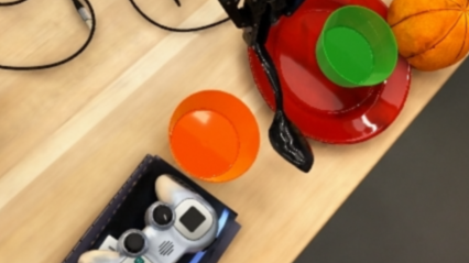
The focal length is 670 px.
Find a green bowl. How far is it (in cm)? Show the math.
Location: (341, 51)
Edges: (315, 46), (397, 46)
Size in the image = 397 - 315 = 82 px
Physical size: about 12.0 cm
Distance = focal length * physical size / size in the image = 670 * 12.0 / 82 = 98.0 cm
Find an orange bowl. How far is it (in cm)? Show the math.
Location: (224, 129)
Edges: (214, 90), (214, 182)
Size in the image = 182 - 90 = 92 px
Physical size: about 11.8 cm
Distance = focal length * physical size / size in the image = 670 * 11.8 / 92 = 85.9 cm
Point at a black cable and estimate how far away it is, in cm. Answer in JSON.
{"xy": [85, 18], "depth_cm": 85.4}
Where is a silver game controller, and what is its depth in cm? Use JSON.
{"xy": [145, 253], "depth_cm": 72.0}
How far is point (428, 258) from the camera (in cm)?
208.1
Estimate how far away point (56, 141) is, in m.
0.822
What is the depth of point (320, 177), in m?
0.939
